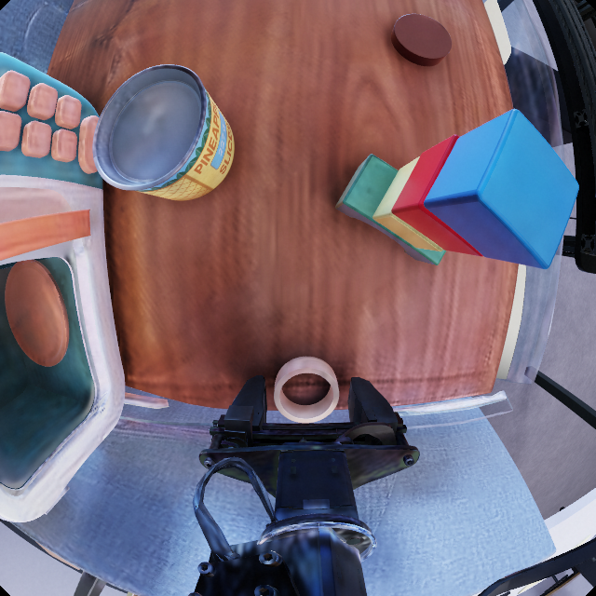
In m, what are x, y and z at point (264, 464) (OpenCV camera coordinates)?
(-0.015, 0.074, 0.112)

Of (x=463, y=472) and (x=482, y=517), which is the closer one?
(x=482, y=517)

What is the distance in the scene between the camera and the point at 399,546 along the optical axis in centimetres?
19.8

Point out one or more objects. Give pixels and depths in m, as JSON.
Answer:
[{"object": "red cube", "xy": [431, 224], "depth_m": 0.085}, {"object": "arch block", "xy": [374, 178], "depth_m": 0.128}, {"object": "blue cube", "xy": [494, 167], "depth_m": 0.046}, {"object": "ring", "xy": [302, 413], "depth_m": 0.179}, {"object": "round block", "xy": [426, 44], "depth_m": 0.120}]

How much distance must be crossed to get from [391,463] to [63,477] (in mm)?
174

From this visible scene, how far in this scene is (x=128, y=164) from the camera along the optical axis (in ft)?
0.37

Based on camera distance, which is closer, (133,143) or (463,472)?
(133,143)

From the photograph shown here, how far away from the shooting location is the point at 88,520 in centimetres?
17.3

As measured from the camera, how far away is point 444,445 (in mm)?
318

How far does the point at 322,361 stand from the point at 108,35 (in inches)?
12.36

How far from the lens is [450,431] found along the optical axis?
0.34 meters

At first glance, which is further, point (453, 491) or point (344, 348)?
point (453, 491)

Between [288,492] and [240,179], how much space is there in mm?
161

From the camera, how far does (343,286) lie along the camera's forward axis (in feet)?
0.56

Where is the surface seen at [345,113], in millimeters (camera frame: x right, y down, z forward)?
(29, -113, 148)

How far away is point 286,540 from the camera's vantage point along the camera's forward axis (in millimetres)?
65

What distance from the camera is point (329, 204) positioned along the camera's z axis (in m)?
0.16

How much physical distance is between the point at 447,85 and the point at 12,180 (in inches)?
10.23
